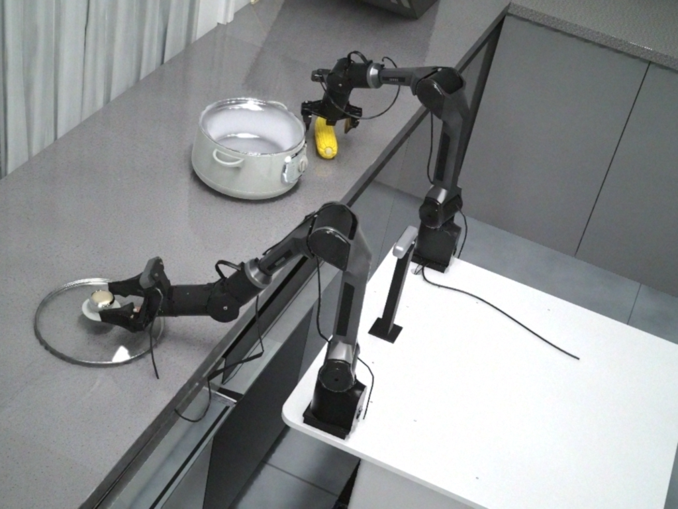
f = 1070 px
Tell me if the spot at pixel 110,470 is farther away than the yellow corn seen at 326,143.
Nope.
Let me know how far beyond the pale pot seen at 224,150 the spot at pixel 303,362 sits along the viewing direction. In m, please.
About 0.53 meters.
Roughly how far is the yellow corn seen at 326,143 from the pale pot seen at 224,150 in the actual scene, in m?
About 0.33 meters.
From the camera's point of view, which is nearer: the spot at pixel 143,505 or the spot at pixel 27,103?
The spot at pixel 143,505.
